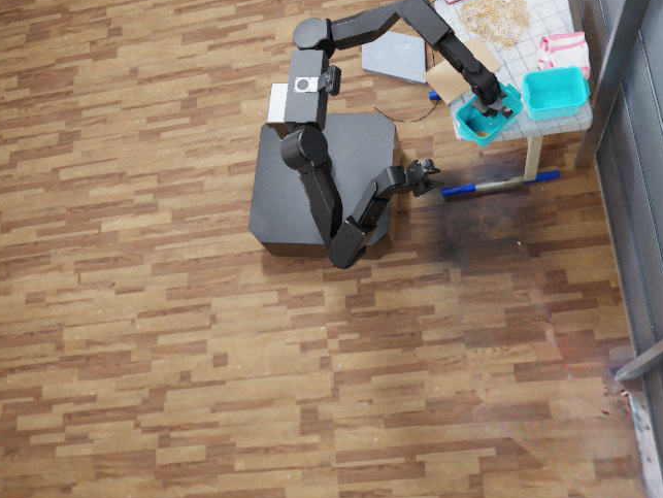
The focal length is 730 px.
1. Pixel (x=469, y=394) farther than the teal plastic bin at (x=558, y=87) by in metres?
0.51
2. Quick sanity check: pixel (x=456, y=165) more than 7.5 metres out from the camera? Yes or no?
No.
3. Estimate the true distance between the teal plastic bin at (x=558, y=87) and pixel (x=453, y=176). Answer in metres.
0.85
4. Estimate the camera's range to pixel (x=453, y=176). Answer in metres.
3.28
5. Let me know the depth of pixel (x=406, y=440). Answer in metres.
3.00
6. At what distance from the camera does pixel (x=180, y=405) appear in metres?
3.22
